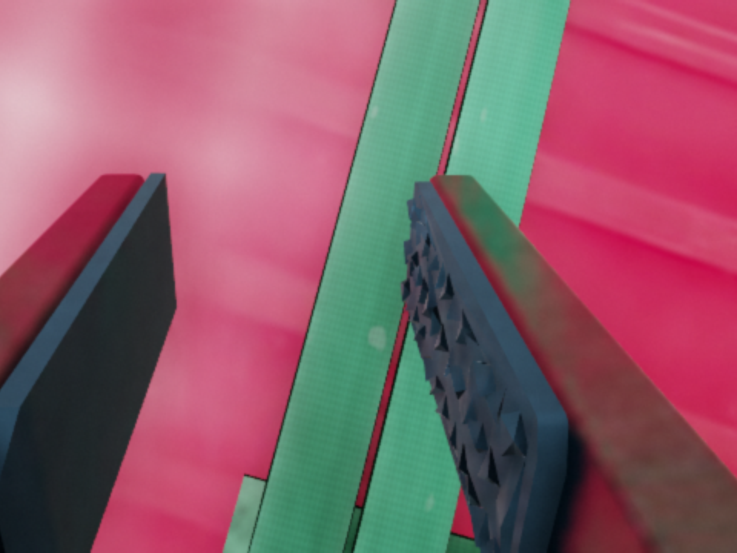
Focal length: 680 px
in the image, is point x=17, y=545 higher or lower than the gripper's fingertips Lower
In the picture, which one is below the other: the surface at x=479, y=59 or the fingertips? The fingertips
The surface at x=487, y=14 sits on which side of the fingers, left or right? Right
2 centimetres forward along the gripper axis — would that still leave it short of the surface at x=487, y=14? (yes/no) Yes
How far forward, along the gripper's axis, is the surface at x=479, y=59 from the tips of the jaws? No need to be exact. 5 centimetres
